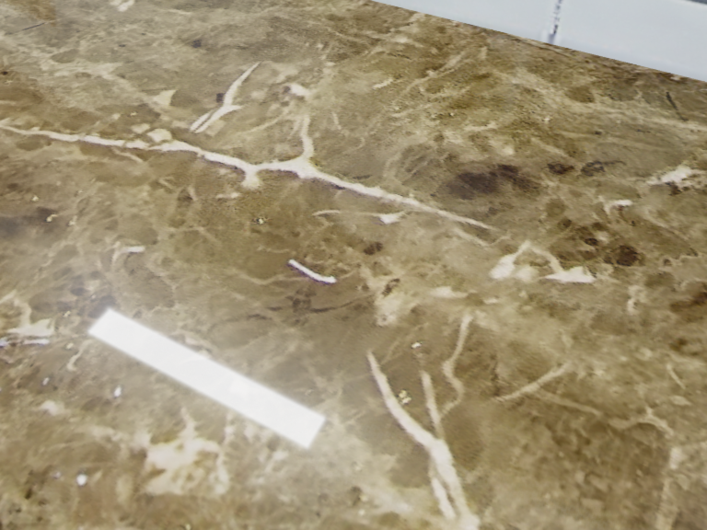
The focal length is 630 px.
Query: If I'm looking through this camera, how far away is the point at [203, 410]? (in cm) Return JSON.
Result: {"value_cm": 24.8}
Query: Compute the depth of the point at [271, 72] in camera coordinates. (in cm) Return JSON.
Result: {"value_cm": 39.1}
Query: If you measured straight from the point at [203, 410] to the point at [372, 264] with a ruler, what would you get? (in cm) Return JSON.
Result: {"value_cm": 10.0}
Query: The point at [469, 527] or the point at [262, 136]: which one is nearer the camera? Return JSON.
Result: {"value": "point at [469, 527]"}
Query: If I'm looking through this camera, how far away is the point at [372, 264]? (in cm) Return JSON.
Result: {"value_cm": 29.2}
